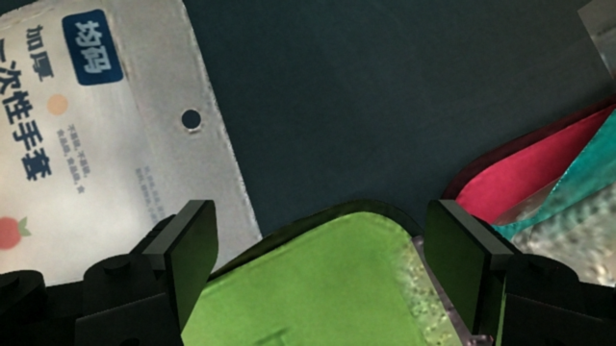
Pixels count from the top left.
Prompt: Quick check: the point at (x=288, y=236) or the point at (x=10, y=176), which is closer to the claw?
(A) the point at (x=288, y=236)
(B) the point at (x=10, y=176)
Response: A

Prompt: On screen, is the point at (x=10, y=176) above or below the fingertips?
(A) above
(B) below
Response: A

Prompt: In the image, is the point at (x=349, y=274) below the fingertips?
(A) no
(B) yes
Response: B

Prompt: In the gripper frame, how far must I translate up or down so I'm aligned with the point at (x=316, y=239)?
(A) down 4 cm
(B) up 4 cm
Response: A

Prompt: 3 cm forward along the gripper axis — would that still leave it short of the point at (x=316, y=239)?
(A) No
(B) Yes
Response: B

